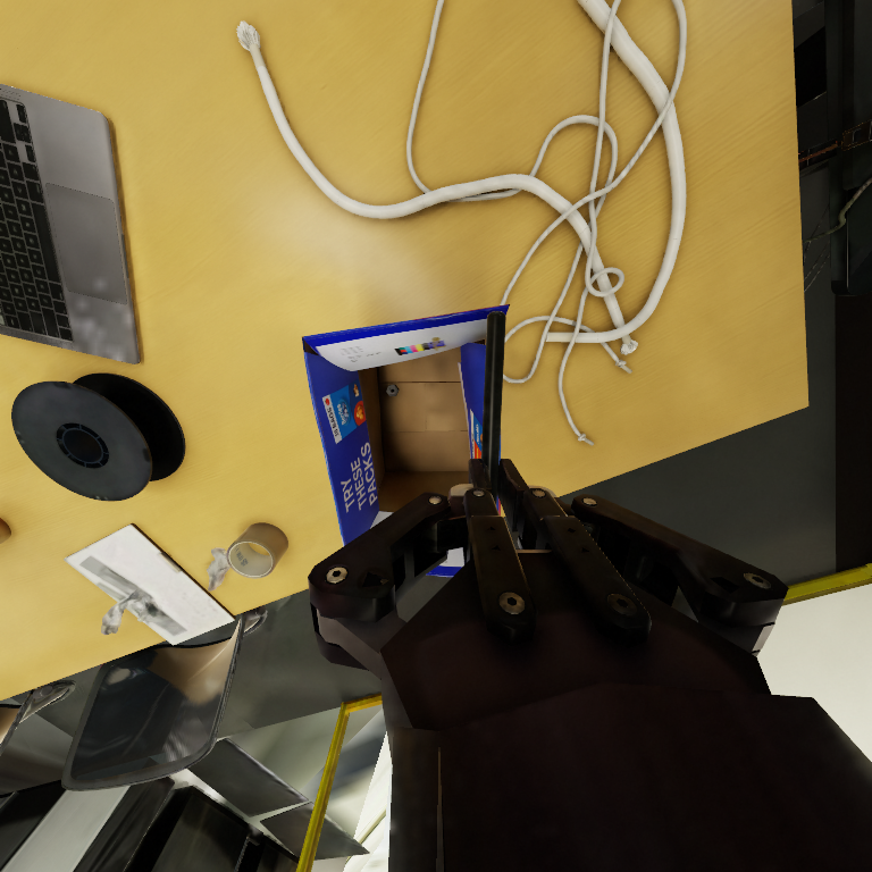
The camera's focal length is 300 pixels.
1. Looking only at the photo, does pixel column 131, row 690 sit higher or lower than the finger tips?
lower
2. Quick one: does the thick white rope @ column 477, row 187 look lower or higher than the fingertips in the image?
higher
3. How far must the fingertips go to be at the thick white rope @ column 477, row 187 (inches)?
14.9 inches
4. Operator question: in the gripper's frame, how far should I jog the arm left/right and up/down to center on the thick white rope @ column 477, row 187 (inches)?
right 0.7 inches, up 9.5 inches
